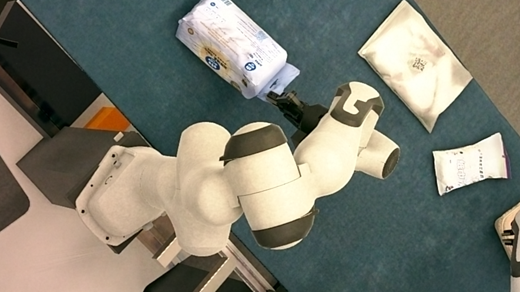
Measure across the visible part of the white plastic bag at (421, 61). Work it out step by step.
Real size: about 17.9 cm
Opposite edges: (391, 89), (443, 42)
Size in pixels = sqrt((443 - 391)^2 + (89 - 42)^2) = 70 px
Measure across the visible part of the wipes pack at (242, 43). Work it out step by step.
Real size: about 13.8 cm
Opposite edges: (216, 72), (258, 26)
Size in pixels = sqrt((258 - 216)^2 + (72 - 26)^2) = 62 px
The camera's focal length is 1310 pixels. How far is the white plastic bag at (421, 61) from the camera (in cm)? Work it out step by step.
Distance = focal length * real size / size in pixels = 1310 * 17.9 / 70 = 335.0 cm
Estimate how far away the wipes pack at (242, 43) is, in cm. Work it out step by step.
Distance = focal length * real size / size in pixels = 1310 * 13.8 / 62 = 291.6 cm
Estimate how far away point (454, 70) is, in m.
3.24
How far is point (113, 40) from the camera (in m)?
2.81
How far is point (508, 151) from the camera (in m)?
3.36
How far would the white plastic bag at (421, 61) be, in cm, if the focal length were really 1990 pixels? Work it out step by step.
Distance = focal length * real size / size in pixels = 1990 * 17.9 / 70 = 508.9 cm
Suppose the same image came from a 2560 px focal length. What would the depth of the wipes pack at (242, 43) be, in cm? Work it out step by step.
Distance = focal length * real size / size in pixels = 2560 * 13.8 / 62 = 569.8 cm
